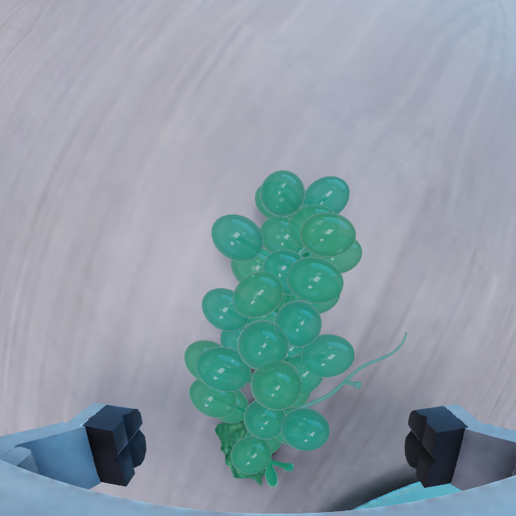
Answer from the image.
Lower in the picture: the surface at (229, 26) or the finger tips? The finger tips
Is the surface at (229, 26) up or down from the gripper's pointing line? Up
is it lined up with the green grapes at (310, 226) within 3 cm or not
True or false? False
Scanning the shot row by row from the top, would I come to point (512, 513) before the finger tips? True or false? False
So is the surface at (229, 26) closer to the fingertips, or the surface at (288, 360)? The surface at (288, 360)
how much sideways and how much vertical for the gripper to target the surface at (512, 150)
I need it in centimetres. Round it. Right by 15 cm, up by 12 cm
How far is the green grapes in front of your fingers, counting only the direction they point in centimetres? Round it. 3 cm
